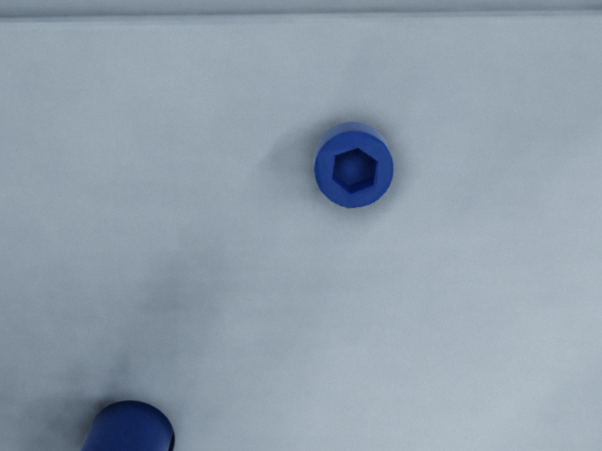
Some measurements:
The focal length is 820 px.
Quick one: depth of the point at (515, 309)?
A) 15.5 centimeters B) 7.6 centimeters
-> A
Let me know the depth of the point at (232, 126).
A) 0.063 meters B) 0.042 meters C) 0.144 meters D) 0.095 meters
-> C
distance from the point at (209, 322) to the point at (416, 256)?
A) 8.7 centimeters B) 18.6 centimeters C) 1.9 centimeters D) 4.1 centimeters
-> D
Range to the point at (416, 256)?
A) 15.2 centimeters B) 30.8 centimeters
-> A
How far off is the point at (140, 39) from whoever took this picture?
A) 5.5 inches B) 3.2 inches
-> A
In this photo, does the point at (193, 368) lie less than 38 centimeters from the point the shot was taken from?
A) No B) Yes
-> B
